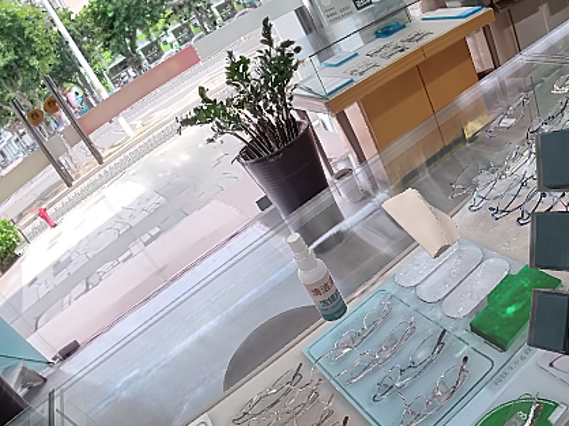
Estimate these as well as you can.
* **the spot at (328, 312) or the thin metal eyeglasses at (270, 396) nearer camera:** the thin metal eyeglasses at (270, 396)
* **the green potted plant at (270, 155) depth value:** 1903 mm
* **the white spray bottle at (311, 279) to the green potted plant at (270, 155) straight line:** 1492 mm
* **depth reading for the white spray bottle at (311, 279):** 448 mm
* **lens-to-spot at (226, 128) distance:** 1865 mm
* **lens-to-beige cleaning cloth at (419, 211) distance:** 551 mm
